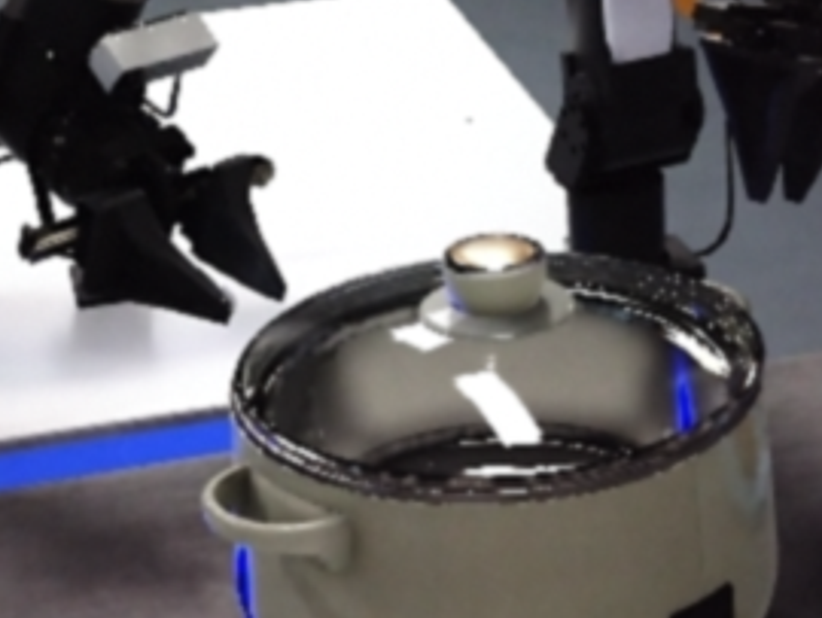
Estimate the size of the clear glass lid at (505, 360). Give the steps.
True size ≈ 23.4 cm
Endpoints: (235, 376), (764, 346)
Size in the image = √((764 - 235)² + (376 - 346)²) = 530 px
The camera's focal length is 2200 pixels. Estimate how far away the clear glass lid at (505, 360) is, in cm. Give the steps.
Distance from the camera = focal length × true size / size in the image = 2200 × 23.4 / 530 = 97.1 cm
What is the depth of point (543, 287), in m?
0.972
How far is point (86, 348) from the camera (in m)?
1.356
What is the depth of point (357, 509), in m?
0.906
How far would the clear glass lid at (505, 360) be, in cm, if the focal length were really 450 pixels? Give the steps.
Distance from the camera = focal length × true size / size in the image = 450 × 23.4 / 530 = 19.9 cm
